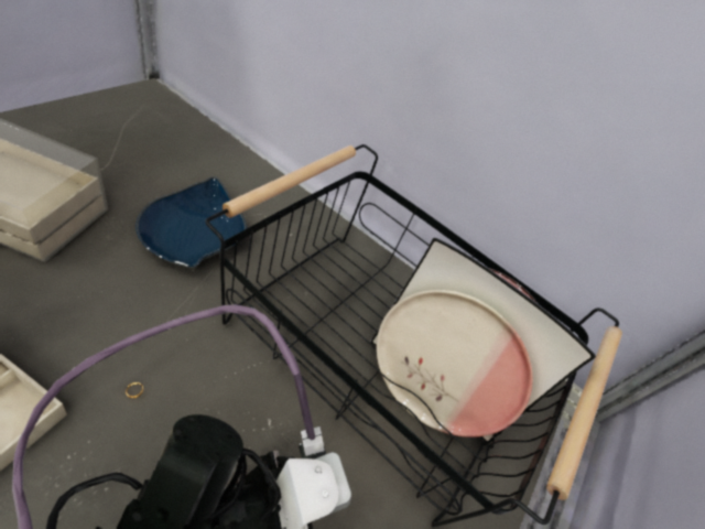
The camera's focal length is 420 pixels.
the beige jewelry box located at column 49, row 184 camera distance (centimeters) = 57.4
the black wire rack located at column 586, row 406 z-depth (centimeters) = 44.5
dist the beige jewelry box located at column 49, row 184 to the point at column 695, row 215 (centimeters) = 84.8
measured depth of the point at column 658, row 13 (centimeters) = 45.8
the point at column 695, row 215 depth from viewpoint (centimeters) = 52.8
